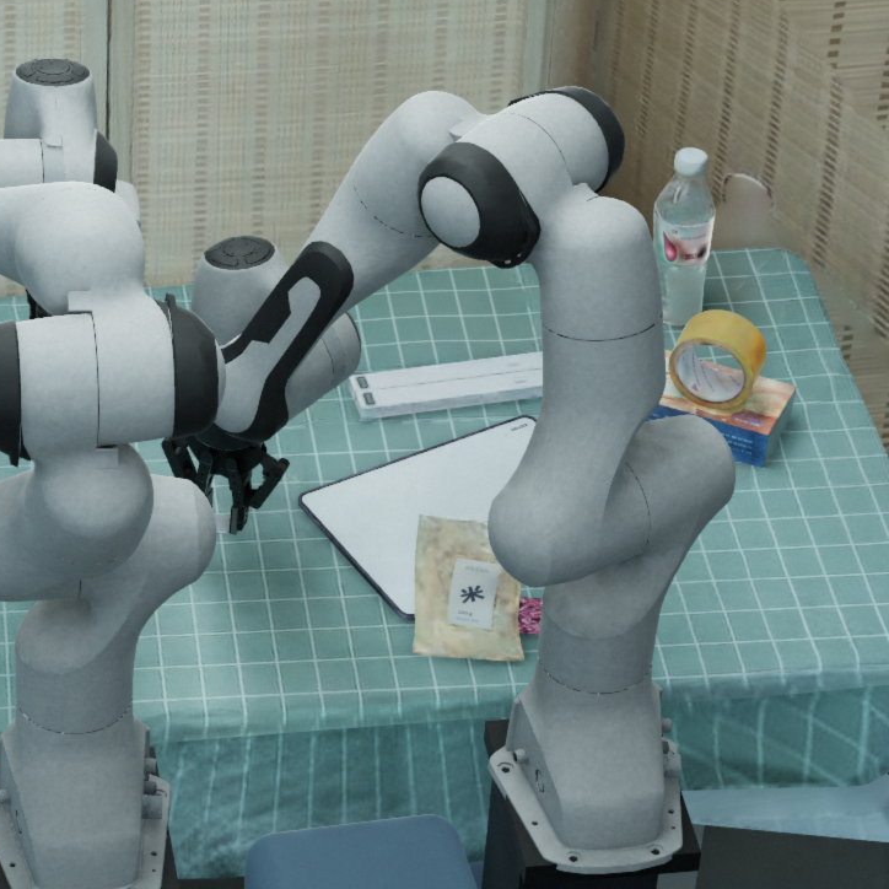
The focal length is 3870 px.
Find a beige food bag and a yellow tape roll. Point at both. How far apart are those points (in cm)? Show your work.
Beige food bag: at (451, 621), depth: about 390.8 cm
Yellow tape roll: at (720, 332), depth: about 413.5 cm
Gap in the image plane: about 42.1 cm
Depth gap = 413.5 - 390.8 = 22.7 cm
Straight-line distance = sqrt(gap in the image plane^2 + depth gap^2) = sqrt(42.1^2 + 22.7^2) = 47.8 cm
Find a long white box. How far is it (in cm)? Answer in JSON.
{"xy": [499, 378], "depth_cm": 426.1}
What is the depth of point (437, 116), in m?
3.508
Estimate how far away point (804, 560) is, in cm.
406.4
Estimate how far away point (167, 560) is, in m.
3.479
